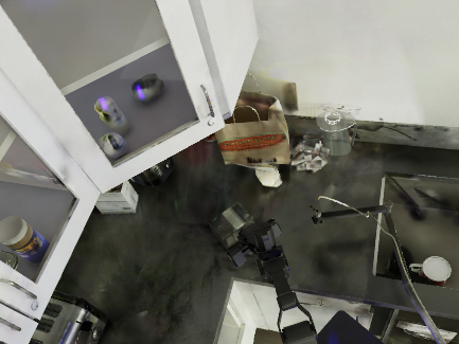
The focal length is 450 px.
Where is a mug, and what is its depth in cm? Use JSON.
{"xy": [433, 266], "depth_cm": 156.1}
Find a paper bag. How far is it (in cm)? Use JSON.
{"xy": [263, 128], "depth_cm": 150.0}
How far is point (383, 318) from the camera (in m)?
1.801
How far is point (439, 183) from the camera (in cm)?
163.0
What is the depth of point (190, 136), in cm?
122.2
